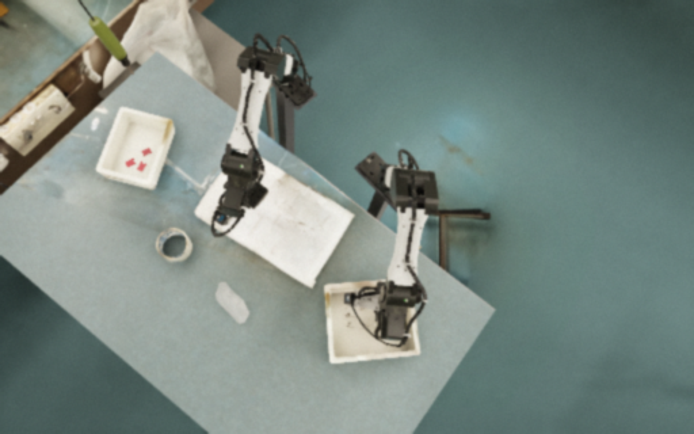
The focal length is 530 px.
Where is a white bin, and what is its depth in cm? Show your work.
Location: (126, 125)
Edges: (124, 182), (148, 114)
Size in pixels = sqrt((148 - 124)**2 + (182 - 114)**2) = 72 px
Actual size ~ 21.0 cm
Distance from the camera = focal length * actual size / size in pixels = 530 * 21.0 / 72 = 154.6 cm
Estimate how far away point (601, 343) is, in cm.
226.8
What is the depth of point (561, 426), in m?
2.157
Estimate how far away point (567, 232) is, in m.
2.399
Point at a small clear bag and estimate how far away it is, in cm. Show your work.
Location: (239, 312)
Edges: (218, 289), (246, 317)
Size in pixels = sqrt((246 - 218)**2 + (317 - 289)**2) = 40 px
Actual size ~ 10.8 cm
Distance from the camera = focal length * actual size / size in pixels = 530 * 10.8 / 40 = 143.1 cm
